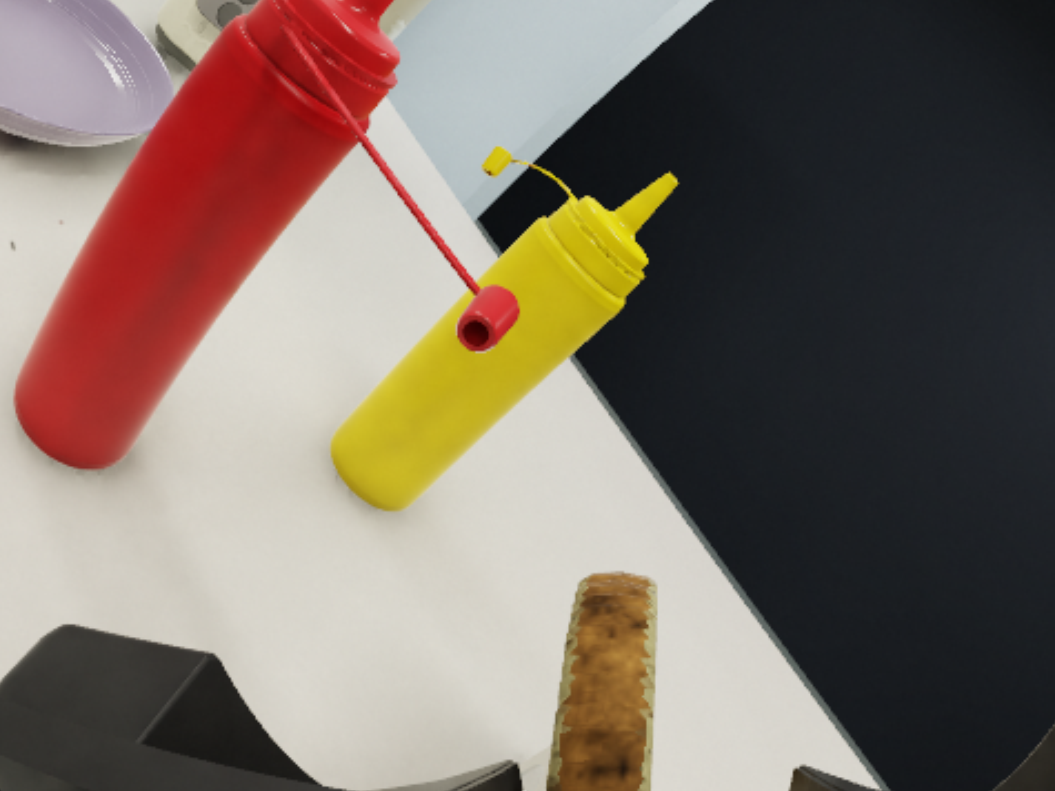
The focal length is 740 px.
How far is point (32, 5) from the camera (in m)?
0.278
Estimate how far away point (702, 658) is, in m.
0.450
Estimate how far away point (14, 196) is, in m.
0.214
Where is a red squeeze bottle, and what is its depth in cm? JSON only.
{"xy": [274, 149], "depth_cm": 14.7}
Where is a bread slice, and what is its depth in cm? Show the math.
Position in the image: (620, 683)
Edges: (557, 691), (655, 696)
Span in the image = √((655 − 557)² + (696 − 691)²) = 98 px
True span ≈ 2.0 cm
Depth = focal length × true span / span in the image = 740 × 2.0 / 98 = 15.1 cm
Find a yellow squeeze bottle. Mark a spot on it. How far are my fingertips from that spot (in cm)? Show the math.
Where the fingertips would meet: at (655, 782), depth ≈ 14.5 cm
Yellow squeeze bottle: at (407, 452), depth ≈ 28.3 cm
Forward = object depth − fingertip depth = 28.3 − 14.5 = 13.8 cm
Right of the fingertips ≈ -9.5 cm
Down from the fingertips ≈ -6.2 cm
Straight-line distance = √(forward² + right² + down²) = √(13.8² + (-9.5)² + (-6.2)²) = 17.9 cm
